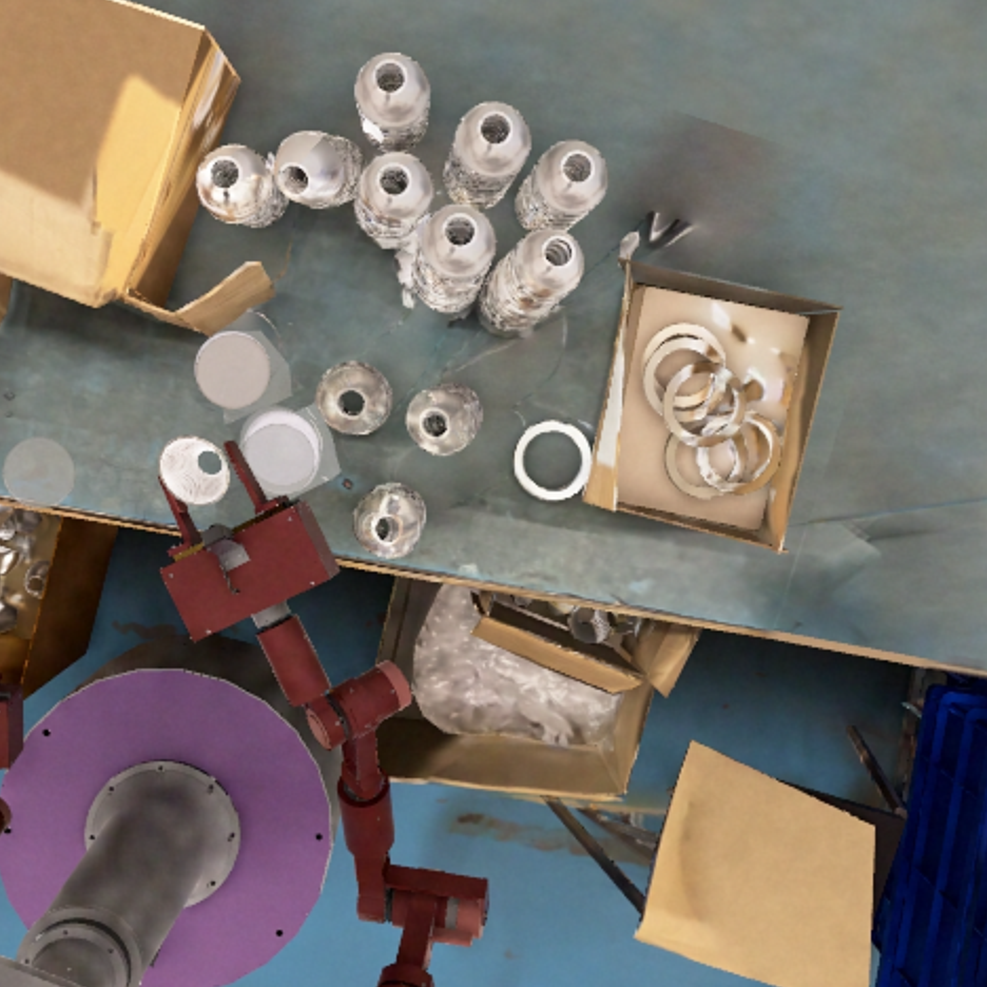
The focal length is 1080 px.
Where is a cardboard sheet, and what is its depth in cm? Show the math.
Position in the image: (732, 844)
Edge pixels: (658, 839), (872, 908)
Span in pixels = sqrt((872 - 658)^2 + (908 - 839)^2) = 225 px
Real span ≈ 34.0 cm
Distance from the camera = focal length * real span / span in pixels = 1080 * 34.0 / 225 = 163.2 cm
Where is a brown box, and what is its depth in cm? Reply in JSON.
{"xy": [79, 104], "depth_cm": 106.8}
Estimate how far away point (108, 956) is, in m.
1.36
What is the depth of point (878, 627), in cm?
132.6
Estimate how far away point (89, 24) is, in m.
1.06
